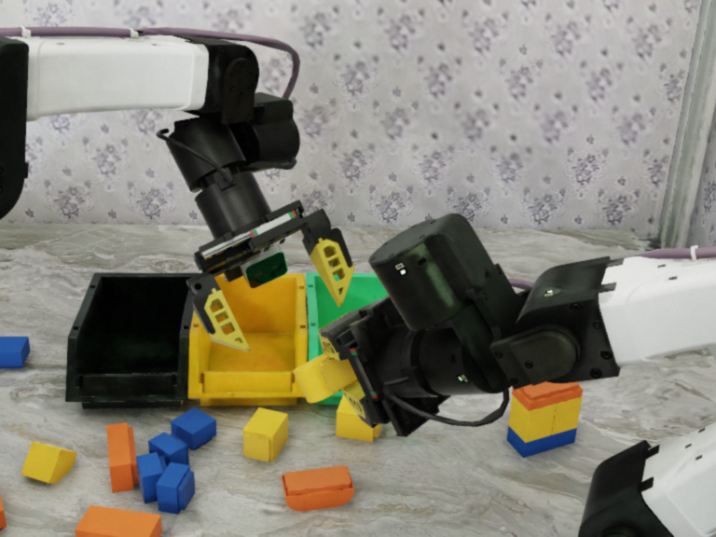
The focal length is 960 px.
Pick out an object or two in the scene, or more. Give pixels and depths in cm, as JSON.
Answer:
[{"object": "blue toy brick", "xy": [196, 421], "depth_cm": 95.5}, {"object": "black container", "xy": [130, 355], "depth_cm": 109.5}, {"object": "yellow toy brick", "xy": [42, 467], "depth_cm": 90.0}]

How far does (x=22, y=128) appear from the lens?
658mm

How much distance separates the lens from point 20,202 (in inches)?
54.81

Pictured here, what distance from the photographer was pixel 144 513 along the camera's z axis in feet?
2.75

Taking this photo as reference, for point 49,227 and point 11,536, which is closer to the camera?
point 11,536

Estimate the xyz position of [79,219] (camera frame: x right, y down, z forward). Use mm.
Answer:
(-403, -71, 1408)

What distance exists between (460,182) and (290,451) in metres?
0.59

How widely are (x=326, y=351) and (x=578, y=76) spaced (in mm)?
724

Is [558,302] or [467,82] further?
[467,82]

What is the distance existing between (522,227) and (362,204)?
0.25 meters

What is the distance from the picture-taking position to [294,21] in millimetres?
1291

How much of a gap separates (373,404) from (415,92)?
27.43 inches

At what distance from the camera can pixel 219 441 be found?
967 millimetres

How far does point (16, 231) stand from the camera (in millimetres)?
1376

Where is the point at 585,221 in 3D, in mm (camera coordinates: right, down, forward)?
(349, -72, 1448)

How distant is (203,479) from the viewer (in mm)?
915

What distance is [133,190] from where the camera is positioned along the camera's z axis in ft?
4.56

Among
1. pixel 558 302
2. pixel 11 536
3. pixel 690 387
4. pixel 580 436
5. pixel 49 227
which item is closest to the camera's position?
pixel 558 302
